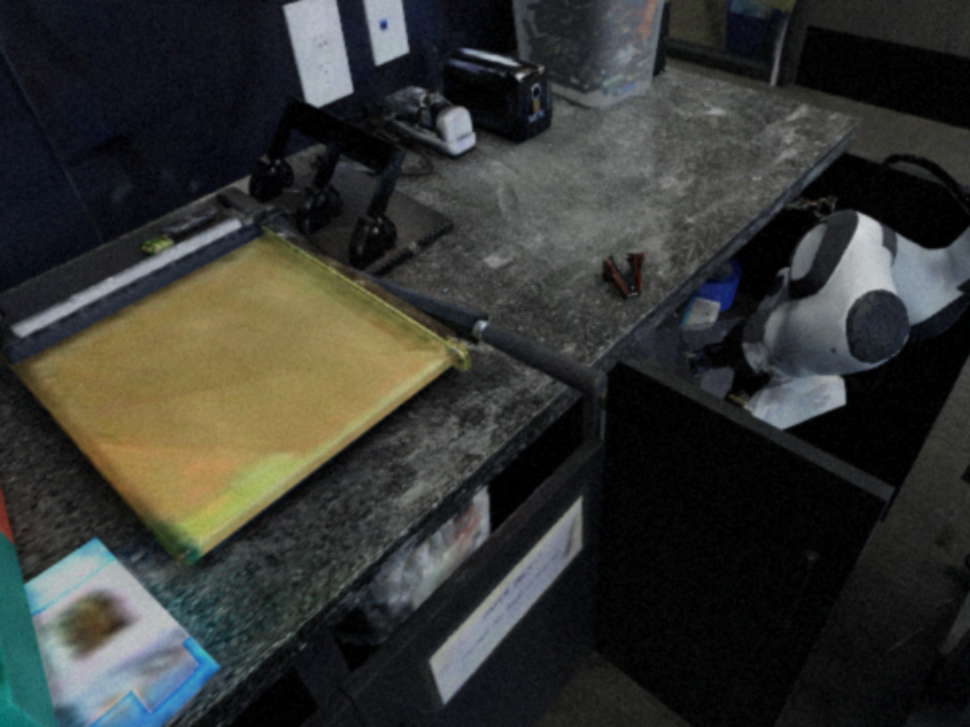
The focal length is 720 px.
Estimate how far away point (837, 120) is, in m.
1.119
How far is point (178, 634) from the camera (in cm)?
54.1
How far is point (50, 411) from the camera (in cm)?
65.0
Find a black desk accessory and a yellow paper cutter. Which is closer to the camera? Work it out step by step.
Black desk accessory: pixel (352, 202), depth: about 95.6 cm
Yellow paper cutter: pixel (178, 316), depth: about 74.4 cm
Compare the depths: 74.4 < 95.6
Closer: yellow paper cutter
